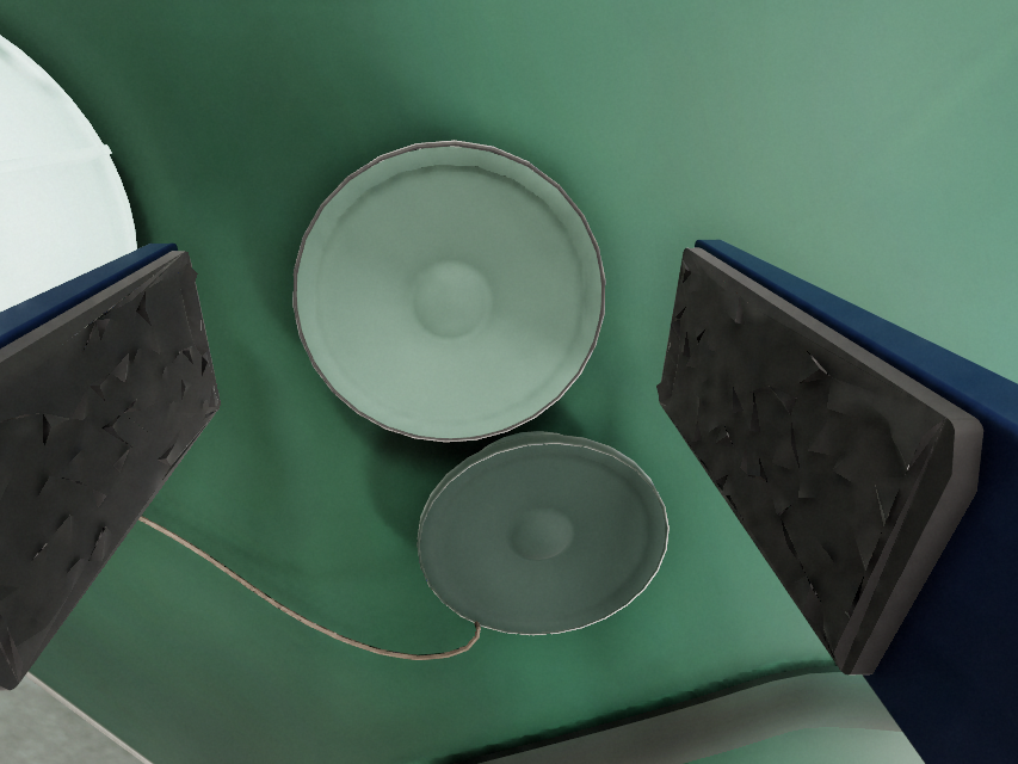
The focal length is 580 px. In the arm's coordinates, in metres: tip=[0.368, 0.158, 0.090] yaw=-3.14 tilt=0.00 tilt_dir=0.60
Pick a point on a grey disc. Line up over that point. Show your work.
Grey disc: at (399, 295)
Where the gripper would land: (440, 307)
Gap right in the picture ≈ -0.007 m
Gap up in the picture ≈ 0.002 m
Picture right, in the arm's axes = (cos(yaw), sin(yaw)) = (cos(-3.14), sin(-3.14)) = (-1.000, -0.002)
Picture up, in the arm's axes = (-sin(yaw), cos(yaw)) = (0.002, -1.000)
Move = gap right × picture right + gap up × picture up = -0.007 × (-1.000, -0.002) + 0.002 × (0.002, -1.000) = (0.007, -0.002) m
New position = tip + move = (0.368, 0.158) + (0.007, -0.002) = (0.375, 0.156) m
Length of the move = √(0.007² + (-0.002)²) = 0.007 m
Lined up before moving (within 0.02 m)? 0.007 < 0.02, so yes
